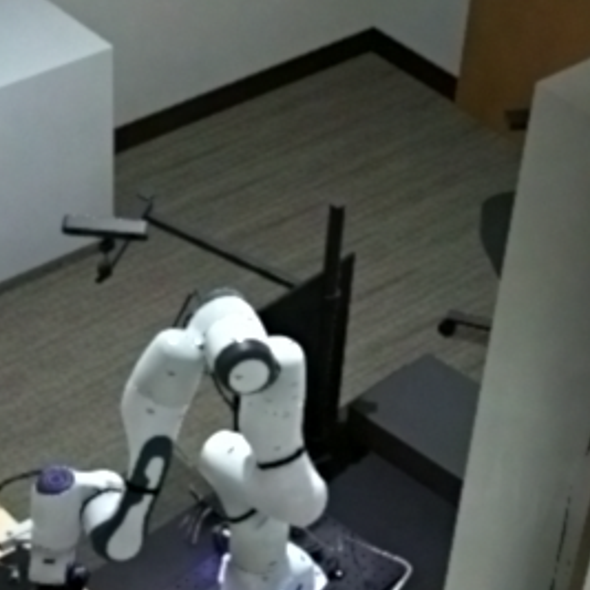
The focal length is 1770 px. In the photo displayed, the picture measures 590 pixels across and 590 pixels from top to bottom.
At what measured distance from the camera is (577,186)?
1733 mm

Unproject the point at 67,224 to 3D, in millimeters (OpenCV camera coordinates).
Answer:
(-453, -140, 3546)

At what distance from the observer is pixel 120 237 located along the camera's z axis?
3552 millimetres

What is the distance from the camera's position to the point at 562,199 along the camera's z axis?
1.757m

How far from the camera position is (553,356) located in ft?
6.073

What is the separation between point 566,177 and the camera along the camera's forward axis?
68.53 inches

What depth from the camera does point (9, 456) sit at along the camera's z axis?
4806 millimetres

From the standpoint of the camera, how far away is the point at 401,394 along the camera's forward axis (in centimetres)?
386.8

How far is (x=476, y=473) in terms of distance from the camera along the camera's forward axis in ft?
6.653

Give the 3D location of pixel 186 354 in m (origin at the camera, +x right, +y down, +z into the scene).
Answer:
(-0.181, 0.100, 2.965)

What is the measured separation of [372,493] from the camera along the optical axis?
374.0cm

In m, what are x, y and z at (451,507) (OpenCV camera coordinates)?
(0.333, 0.449, 3.721)
